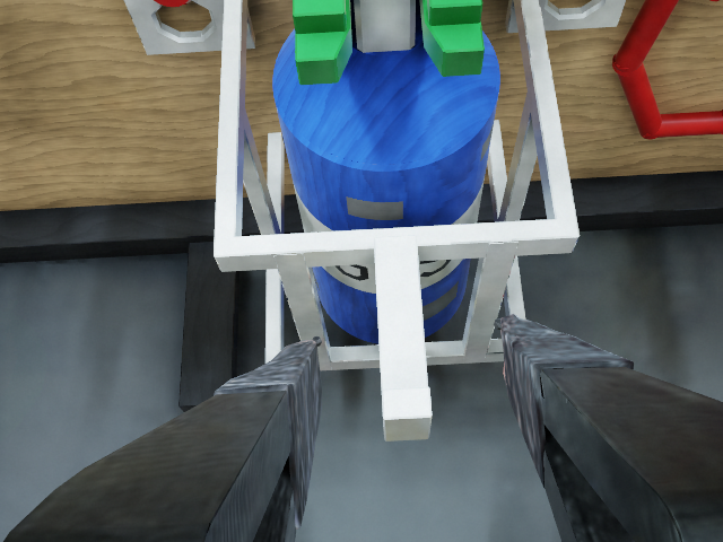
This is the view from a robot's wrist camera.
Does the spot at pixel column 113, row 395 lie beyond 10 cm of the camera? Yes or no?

yes

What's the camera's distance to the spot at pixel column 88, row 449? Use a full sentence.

From the viewpoint of this photo, the spot at pixel column 88, row 449 is 25.0 cm away.

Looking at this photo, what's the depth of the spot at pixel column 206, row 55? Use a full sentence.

From where the picture was taken, the spot at pixel column 206, row 55 is about 20.9 cm away.

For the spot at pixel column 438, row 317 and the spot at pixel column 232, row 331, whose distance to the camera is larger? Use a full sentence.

As for the spot at pixel column 438, row 317 and the spot at pixel column 232, row 331, the farther away is the spot at pixel column 232, row 331.

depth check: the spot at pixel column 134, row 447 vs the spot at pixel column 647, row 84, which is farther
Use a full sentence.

Given the spot at pixel column 134, row 447 and the spot at pixel column 647, row 84, the farther one from the lens is the spot at pixel column 647, row 84.

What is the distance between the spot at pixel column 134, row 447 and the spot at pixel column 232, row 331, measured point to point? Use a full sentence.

Going straight from the spot at pixel column 134, row 447 to the spot at pixel column 232, row 331 covers 15.7 cm.

